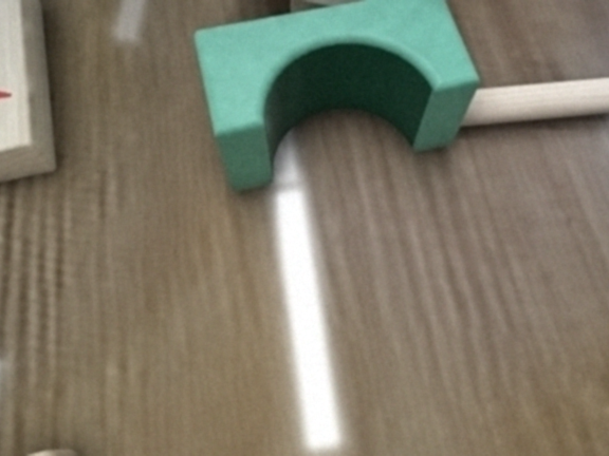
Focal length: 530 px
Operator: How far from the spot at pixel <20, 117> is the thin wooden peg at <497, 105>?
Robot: I'd say 118 mm.
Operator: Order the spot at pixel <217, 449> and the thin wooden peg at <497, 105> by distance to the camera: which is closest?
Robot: Pretty sure it's the spot at pixel <217, 449>.
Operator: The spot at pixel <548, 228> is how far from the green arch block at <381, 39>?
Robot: About 63 mm.
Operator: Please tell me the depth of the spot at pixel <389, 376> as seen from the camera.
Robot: Maybe 119 mm.
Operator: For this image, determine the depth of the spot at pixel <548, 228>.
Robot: About 132 mm.
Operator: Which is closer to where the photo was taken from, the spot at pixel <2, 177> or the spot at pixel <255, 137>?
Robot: That would be the spot at pixel <255, 137>.
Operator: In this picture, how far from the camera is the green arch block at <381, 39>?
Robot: Estimated at 119 mm.
